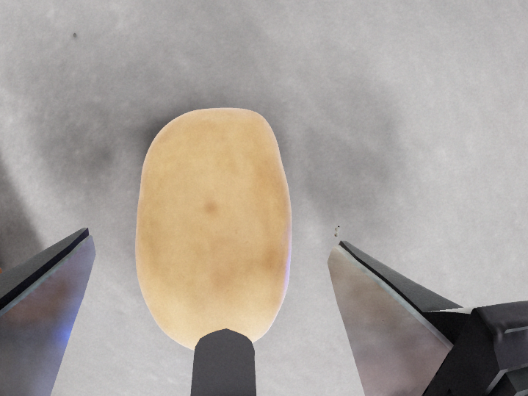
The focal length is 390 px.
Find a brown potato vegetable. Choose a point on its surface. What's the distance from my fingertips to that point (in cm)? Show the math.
Where the fingertips would meet: pixel (216, 244), depth ≈ 13.5 cm
Brown potato vegetable: pixel (241, 242), depth ≈ 11.5 cm
Ahead = object depth - fingertip depth = 11.5 - 13.5 = -2.0 cm
Right of the fingertips ≈ 0.8 cm
Down from the fingertips ≈ -0.3 cm
Total distance = sqrt(ahead^2 + right^2 + down^2) = sqrt((-2.0)^2 + 0.8^2 + (-0.3)^2) = 2.2 cm
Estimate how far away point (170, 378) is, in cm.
18.7
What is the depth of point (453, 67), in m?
0.149
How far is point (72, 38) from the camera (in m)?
0.166
